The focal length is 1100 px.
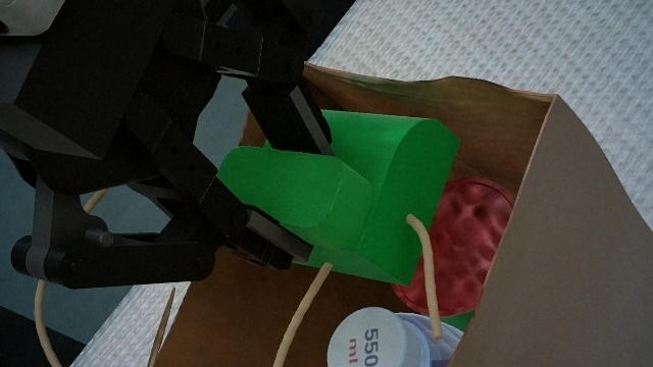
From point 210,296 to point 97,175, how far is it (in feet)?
0.457

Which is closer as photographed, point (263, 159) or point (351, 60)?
point (263, 159)

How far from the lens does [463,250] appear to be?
0.475m

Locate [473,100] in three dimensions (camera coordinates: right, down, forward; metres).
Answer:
(0.056, -0.032, 0.421)

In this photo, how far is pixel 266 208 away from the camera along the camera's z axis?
382 millimetres

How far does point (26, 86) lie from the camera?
0.218 metres

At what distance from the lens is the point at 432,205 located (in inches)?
15.93

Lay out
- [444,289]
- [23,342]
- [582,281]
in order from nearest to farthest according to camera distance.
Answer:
[582,281]
[444,289]
[23,342]

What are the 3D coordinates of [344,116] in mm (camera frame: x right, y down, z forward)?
(7, -25, 414)

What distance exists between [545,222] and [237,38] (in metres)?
0.133

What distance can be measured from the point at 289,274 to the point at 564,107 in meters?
0.153

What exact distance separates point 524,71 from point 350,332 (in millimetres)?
365

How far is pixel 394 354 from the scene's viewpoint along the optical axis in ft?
1.382

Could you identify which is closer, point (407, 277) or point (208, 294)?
point (407, 277)

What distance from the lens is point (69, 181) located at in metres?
0.310

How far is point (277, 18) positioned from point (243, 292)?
0.435 ft

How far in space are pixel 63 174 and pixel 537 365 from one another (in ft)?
0.663

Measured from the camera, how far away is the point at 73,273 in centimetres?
31.0

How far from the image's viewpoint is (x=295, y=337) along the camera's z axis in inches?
19.49

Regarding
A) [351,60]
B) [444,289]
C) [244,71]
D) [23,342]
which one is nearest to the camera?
[244,71]

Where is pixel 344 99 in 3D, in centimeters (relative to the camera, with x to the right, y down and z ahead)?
(0.8, -3.8, 50.0)

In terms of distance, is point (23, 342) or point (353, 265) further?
point (23, 342)

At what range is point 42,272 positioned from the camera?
12.37 inches
